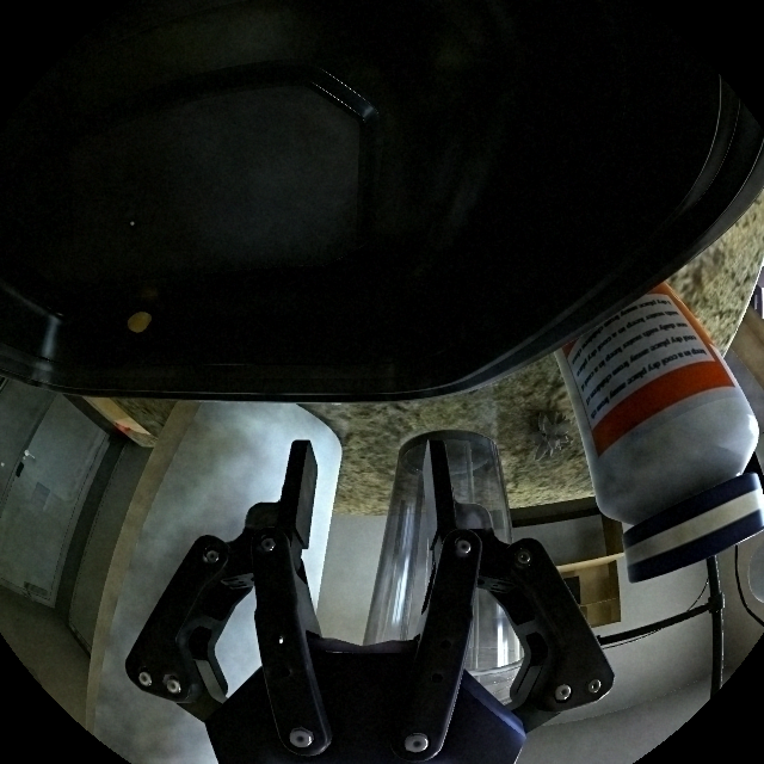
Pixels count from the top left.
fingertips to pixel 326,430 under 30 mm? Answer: No.
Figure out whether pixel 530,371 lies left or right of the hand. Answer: Pretty sure it's right.
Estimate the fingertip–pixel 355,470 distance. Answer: Estimated at 140 mm.
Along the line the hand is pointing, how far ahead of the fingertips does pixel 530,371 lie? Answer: Estimated 39 mm.
